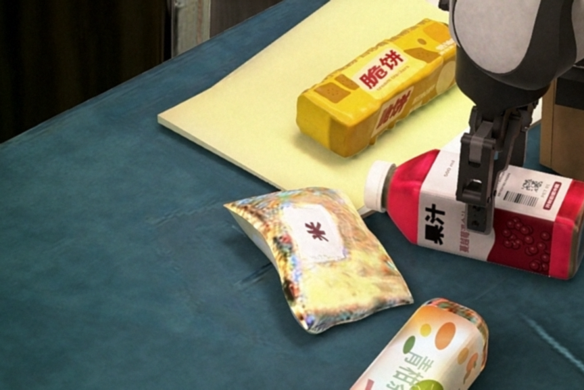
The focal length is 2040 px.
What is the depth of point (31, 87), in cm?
208.1
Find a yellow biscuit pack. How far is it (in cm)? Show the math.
Position in the image: (346, 114)
Edges: (359, 55), (401, 119)
Span in pixels = √((401 − 359)² + (119 − 55)²) = 77 px
Real span ≈ 6.6 cm
Depth = focal length × real span / span in pixels = 2040 × 6.6 / 77 = 174.9 cm
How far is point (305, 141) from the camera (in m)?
1.771
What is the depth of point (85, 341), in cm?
158.6
